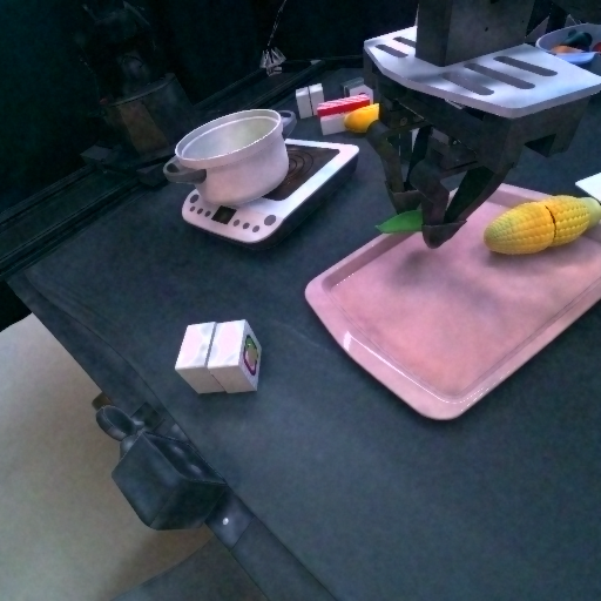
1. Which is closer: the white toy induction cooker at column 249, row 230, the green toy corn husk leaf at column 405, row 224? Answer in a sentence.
In the depth comparison of the white toy induction cooker at column 249, row 230 and the green toy corn husk leaf at column 405, row 224, the closer one is the green toy corn husk leaf.
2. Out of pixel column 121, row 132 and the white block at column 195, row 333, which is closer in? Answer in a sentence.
Between pixel column 121, row 132 and the white block at column 195, row 333, the one closer to the camera is the white block at column 195, row 333.
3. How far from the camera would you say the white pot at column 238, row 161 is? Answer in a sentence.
In this image, the depth of the white pot at column 238, row 161 is roughly 307 mm.
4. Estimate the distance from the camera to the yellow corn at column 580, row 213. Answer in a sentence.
The camera is separated from the yellow corn at column 580, row 213 by 231 mm.
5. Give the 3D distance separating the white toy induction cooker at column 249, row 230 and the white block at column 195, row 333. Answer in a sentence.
Taking depth into account, the white toy induction cooker at column 249, row 230 and the white block at column 195, row 333 are 134 mm apart.
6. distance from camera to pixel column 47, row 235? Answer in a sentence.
Relative to the camera, pixel column 47, row 235 sits at a depth of 447 mm.
